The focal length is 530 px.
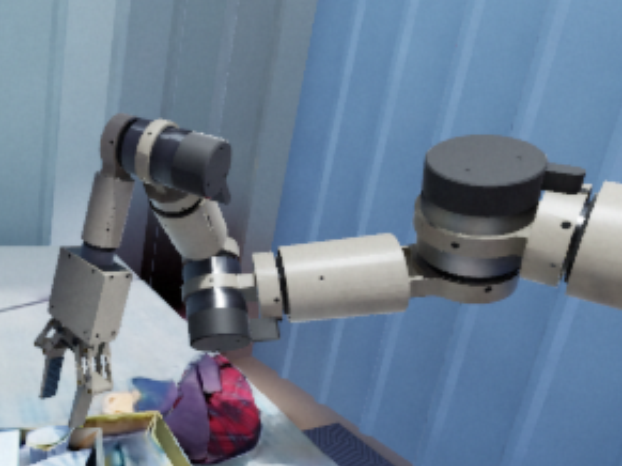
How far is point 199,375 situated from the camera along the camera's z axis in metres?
0.98

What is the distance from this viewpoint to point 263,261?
0.69 meters

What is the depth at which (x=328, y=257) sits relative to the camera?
0.69 metres

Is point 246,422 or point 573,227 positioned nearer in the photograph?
point 573,227

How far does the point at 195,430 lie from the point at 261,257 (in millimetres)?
326

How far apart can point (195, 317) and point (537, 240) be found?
1.175 ft

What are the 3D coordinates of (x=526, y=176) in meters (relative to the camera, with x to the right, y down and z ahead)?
(0.185, -0.056, 0.632)

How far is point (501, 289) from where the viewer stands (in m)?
0.71

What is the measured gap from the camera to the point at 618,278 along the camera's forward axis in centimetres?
61.7

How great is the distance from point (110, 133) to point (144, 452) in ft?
1.62

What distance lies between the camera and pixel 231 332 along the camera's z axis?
64.7cm

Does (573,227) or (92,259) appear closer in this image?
(92,259)

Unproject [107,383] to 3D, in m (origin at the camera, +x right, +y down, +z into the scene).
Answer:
(-0.218, 0.164, 0.536)

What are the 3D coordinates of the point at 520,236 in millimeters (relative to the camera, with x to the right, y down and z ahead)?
(188, 3, 660)

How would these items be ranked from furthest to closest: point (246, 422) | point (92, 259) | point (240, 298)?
point (246, 422) > point (240, 298) > point (92, 259)

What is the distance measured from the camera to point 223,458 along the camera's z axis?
79.5cm

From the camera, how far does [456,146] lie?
0.69 meters

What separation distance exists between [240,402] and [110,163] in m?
0.58

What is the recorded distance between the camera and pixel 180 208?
1.788 ft

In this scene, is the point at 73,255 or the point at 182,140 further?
the point at 73,255

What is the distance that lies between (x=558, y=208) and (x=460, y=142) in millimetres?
119

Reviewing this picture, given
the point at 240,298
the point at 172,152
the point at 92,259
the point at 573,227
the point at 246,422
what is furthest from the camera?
the point at 246,422

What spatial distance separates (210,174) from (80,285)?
187mm
